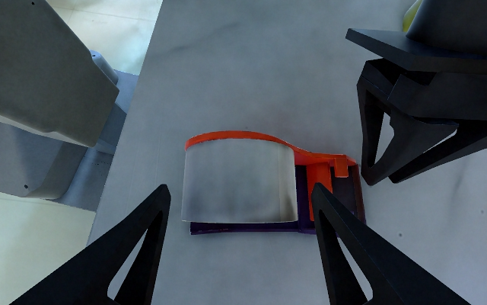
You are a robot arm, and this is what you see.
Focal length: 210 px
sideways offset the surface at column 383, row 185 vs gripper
5.9 inches to the right
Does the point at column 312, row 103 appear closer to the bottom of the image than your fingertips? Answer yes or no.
No
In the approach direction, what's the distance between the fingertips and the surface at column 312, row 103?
Approx. 5.5 inches
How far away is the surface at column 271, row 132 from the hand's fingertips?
Approx. 4.6 inches
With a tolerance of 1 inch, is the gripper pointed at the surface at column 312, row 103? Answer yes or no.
No
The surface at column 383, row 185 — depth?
Approx. 8.8 inches
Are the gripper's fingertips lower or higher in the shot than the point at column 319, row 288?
Higher
